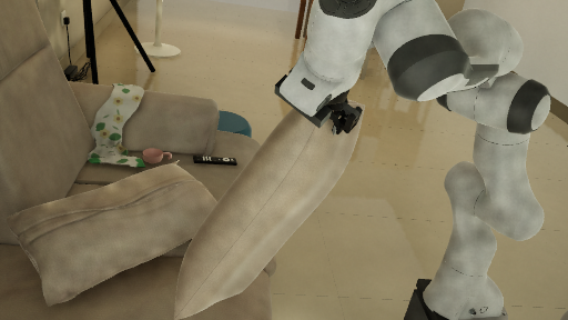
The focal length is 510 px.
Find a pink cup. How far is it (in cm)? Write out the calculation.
Location: (156, 156)
Edge pixels: (143, 155), (171, 155)
Size in pixels = 171 - 143 = 28 px
Real size ~ 10.0 cm
Depth = focal length * real size / size in pixels = 510 * 10.0 / 28 = 182.1 cm
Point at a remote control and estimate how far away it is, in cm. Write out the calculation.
Location: (196, 159)
Edge pixels: (193, 159), (236, 161)
Size in pixels = sqrt((236 - 193)**2 + (161 - 159)**2) = 43 px
Real size ~ 15.6 cm
Depth = focal length * real size / size in pixels = 510 * 15.6 / 43 = 185.0 cm
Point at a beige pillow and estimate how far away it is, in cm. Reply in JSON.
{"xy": [239, 227], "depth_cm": 94.2}
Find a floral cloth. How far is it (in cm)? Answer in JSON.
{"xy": [114, 108], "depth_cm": 179.1}
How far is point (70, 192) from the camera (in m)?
1.544
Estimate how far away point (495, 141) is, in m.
1.065
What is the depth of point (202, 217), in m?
1.371
